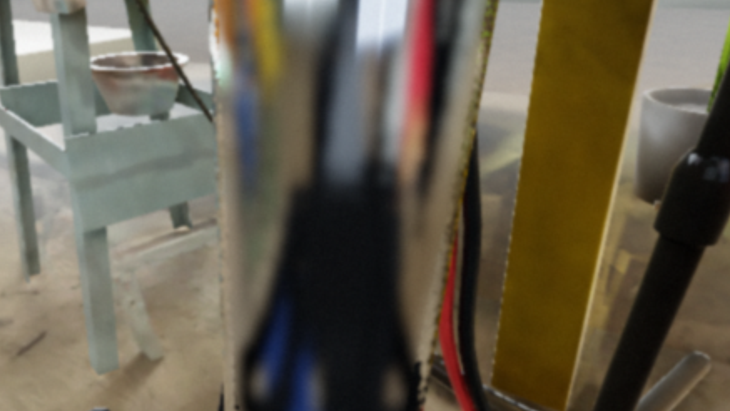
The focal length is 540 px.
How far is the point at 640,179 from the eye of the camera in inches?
56.91

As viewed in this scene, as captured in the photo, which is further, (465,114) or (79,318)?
(79,318)

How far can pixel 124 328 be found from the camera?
86.1cm

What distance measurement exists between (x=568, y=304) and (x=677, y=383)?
0.22m

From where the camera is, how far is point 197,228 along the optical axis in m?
1.21

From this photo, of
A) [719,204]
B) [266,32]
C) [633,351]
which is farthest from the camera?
[633,351]

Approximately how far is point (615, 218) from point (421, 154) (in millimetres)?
1422

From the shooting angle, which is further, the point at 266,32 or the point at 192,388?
the point at 192,388

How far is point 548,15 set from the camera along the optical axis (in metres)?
0.61

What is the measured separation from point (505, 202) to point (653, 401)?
0.73 metres

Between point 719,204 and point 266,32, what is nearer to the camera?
point 266,32

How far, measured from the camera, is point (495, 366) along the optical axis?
786 millimetres

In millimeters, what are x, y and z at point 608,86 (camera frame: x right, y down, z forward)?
(251, -123, 611)

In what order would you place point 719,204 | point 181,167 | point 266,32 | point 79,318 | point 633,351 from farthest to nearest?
1. point 79,318
2. point 181,167
3. point 633,351
4. point 719,204
5. point 266,32

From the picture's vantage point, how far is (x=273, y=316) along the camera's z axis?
0.229 ft

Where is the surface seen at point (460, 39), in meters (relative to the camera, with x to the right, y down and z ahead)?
(0.010, -0.017, 0.060)

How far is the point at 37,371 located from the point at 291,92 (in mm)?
885

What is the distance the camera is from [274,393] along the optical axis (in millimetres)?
75

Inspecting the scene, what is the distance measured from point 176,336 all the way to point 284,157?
2.865ft

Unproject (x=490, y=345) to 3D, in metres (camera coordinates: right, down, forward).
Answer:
(0.197, 0.225, 0.889)

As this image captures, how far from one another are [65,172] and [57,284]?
1.362 feet

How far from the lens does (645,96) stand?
1.42 meters

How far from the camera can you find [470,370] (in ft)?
0.76
